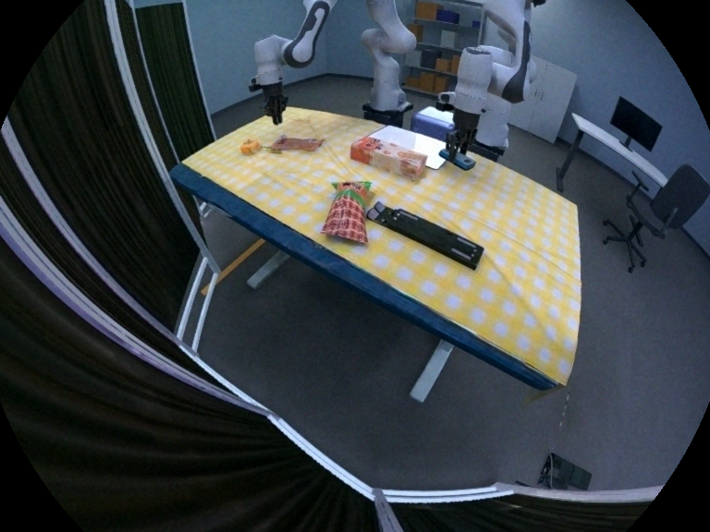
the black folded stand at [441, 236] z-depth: 542 millimetres
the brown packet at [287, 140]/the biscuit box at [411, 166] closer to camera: The biscuit box
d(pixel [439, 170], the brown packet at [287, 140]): 541 millimetres
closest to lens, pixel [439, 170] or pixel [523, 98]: Pixel [523, 98]
